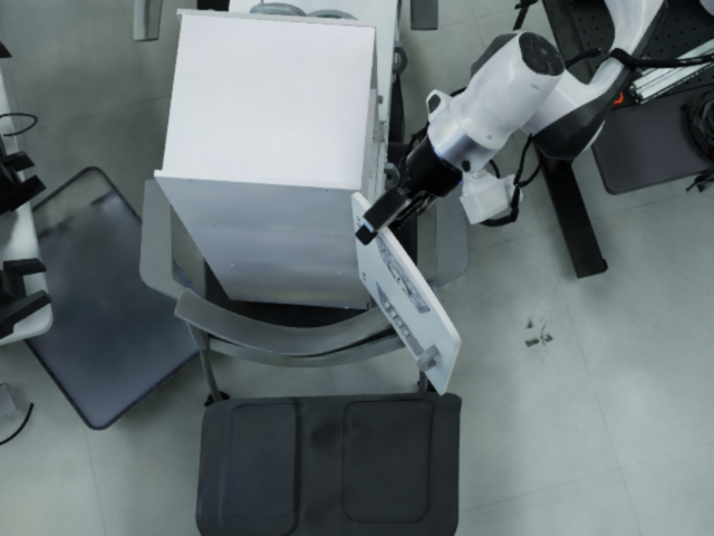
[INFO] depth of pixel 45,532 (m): 2.71
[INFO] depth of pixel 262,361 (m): 2.34
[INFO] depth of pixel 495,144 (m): 1.44
